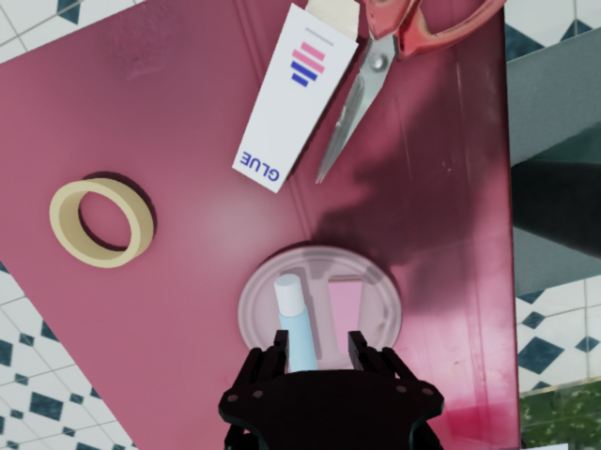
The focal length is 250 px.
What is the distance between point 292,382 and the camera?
0.359 ft

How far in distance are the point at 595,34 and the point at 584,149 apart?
0.599 feet

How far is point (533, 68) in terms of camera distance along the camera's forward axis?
0.412 meters

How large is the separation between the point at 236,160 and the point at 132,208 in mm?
101

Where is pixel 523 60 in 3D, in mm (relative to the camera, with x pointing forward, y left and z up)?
(413, -375, 277)

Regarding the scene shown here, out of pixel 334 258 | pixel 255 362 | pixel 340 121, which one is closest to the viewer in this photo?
pixel 255 362

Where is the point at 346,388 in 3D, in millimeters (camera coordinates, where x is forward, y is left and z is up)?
(105, -19, -70)

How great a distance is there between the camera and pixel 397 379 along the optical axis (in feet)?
0.360

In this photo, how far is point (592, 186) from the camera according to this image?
0.317m

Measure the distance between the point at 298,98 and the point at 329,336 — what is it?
214mm

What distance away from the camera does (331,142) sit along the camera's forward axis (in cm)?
17.9

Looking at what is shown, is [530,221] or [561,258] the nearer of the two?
[530,221]

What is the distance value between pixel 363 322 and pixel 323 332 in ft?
0.135

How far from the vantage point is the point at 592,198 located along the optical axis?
12.22 inches

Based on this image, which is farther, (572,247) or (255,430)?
(572,247)

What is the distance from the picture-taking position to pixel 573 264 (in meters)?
0.513

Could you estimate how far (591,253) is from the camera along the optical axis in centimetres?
32.6

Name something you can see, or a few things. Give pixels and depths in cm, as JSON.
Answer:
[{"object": "white glue box", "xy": [297, 109], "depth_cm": 15.7}, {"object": "beige tape roll", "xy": [74, 231], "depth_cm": 21.6}, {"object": "red handled scissors", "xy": [389, 48], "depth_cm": 16.0}, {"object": "pink sanding block", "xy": [343, 320], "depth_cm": 22.8}]
